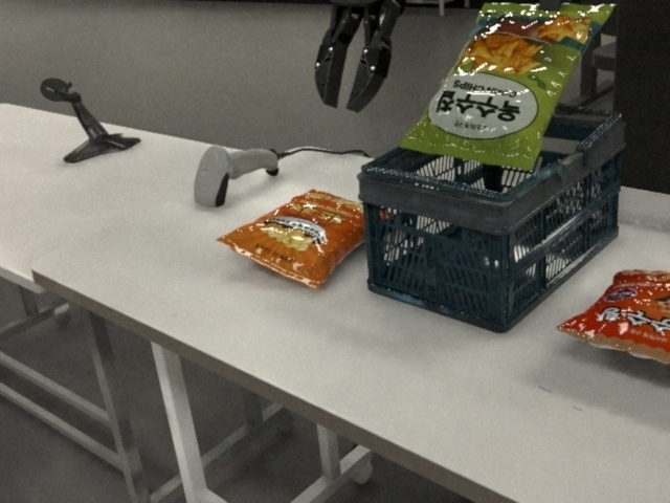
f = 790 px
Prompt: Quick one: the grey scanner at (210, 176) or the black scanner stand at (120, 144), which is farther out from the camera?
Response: black scanner stand

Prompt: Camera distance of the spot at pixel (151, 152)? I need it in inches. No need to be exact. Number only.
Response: 69

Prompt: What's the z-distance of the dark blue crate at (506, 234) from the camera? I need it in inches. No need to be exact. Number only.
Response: 32

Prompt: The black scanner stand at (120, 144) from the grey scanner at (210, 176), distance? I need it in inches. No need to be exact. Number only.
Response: 23

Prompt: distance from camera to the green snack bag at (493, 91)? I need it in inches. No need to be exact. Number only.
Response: 35

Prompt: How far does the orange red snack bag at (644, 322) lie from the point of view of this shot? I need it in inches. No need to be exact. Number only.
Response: 30

